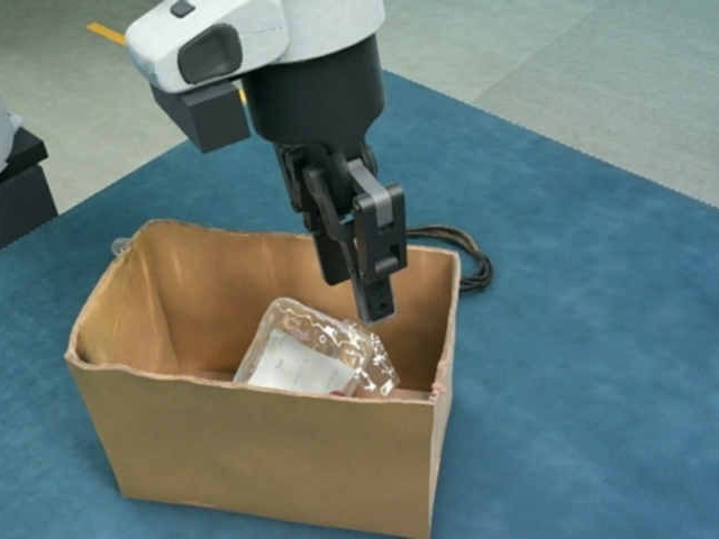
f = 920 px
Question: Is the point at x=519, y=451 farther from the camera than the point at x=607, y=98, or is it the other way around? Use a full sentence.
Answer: From the camera's viewpoint, the farther of the point at x=519, y=451 and the point at x=607, y=98 is the point at x=607, y=98.

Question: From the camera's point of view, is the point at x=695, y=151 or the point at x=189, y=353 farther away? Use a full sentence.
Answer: Given the point at x=189, y=353 and the point at x=695, y=151, the farther one from the lens is the point at x=695, y=151.

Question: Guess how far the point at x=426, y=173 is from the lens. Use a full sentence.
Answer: The depth of the point at x=426, y=173 is 951 mm.

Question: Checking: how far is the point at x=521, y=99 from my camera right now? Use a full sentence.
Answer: The point at x=521, y=99 sits 2407 mm from the camera.

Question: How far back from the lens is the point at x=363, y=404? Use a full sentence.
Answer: The camera depth at the point at x=363, y=404 is 538 mm.

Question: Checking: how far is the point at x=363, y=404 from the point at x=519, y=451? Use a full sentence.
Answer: The 3D distance between the point at x=363, y=404 and the point at x=519, y=451 comes to 201 mm.

